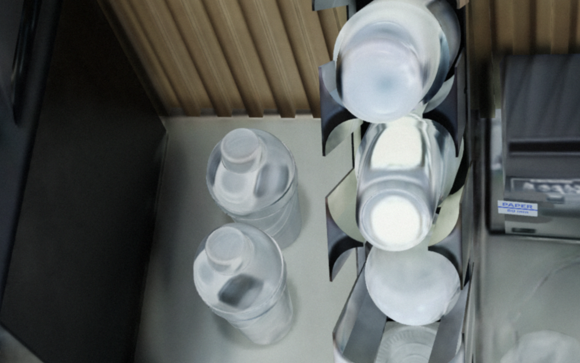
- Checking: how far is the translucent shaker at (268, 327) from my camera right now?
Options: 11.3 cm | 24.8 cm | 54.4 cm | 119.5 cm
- 119.5 cm
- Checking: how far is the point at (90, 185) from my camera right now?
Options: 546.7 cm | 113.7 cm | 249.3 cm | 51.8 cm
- 113.7 cm
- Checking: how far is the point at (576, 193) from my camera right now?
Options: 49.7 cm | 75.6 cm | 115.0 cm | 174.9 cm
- 115.0 cm
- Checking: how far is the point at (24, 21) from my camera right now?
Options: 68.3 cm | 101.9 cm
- 101.9 cm
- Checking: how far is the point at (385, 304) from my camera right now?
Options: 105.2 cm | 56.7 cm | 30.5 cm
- 105.2 cm
